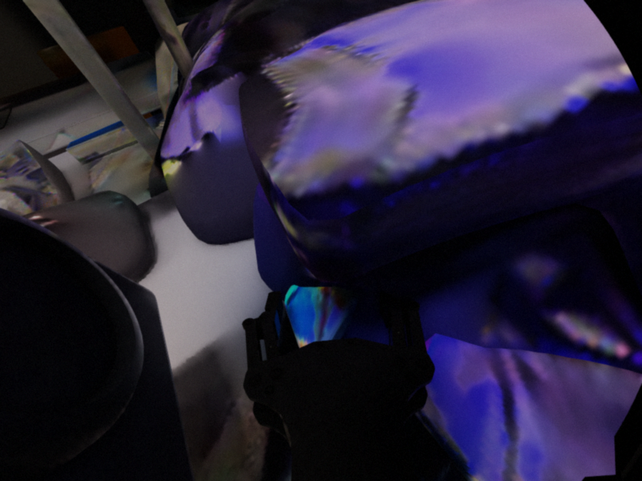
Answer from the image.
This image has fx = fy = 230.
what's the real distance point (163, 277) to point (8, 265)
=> Around 218 millimetres, point to point.
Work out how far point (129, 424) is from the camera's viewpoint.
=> 73 millimetres.
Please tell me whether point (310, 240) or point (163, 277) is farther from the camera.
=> That would be point (163, 277).
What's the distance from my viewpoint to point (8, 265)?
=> Approximately 64 millimetres.
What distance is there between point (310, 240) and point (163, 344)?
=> Best guess: 97 millimetres.
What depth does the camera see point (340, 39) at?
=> Somewhere near 212 millimetres.
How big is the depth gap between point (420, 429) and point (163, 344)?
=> That's about 33 millimetres.
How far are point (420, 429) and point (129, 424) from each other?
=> Roughly 158 millimetres in a straight line.
